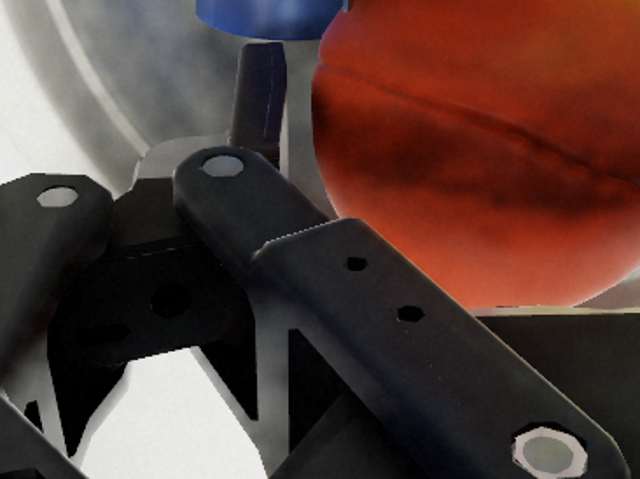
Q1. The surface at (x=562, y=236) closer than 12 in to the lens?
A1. Yes

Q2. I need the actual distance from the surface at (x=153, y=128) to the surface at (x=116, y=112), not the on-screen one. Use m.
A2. ~0.008 m

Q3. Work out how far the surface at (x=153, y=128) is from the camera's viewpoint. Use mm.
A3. ~155 mm

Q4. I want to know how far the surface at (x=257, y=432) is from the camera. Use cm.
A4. ~11.4 cm

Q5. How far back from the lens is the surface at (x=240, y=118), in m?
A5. ~0.132 m

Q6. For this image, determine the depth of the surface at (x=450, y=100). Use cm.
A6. ~12.4 cm

